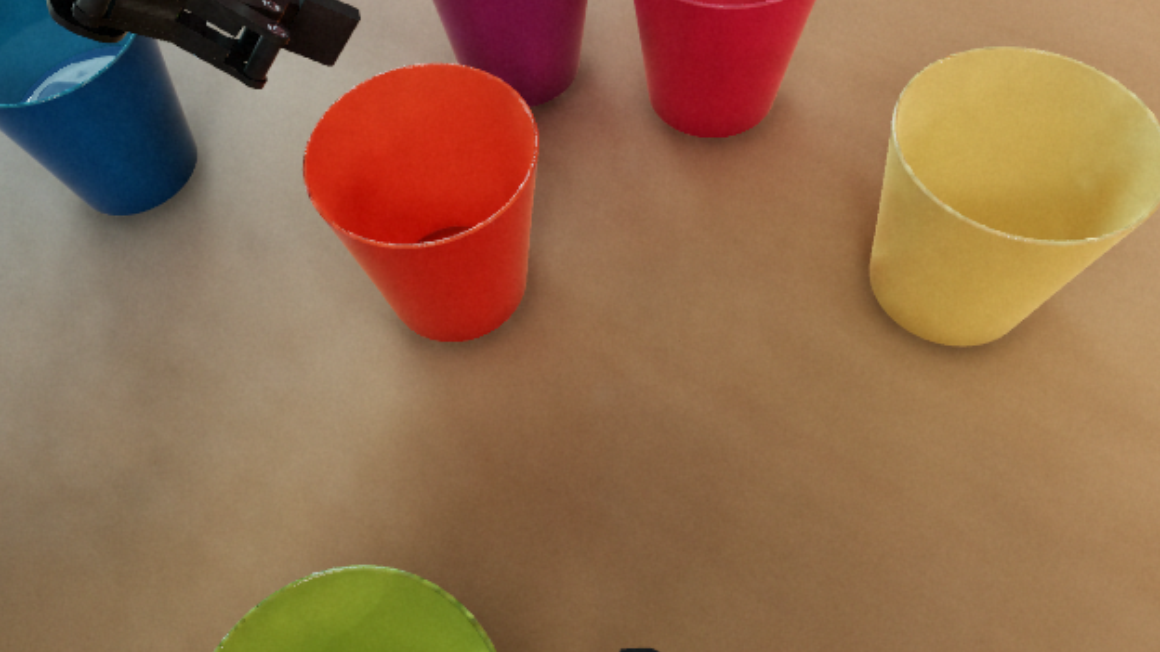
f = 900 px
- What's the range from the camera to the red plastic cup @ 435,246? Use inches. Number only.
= 10.4
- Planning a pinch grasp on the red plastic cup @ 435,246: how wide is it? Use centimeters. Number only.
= 7.1
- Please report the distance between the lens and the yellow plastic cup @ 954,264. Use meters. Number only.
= 0.270
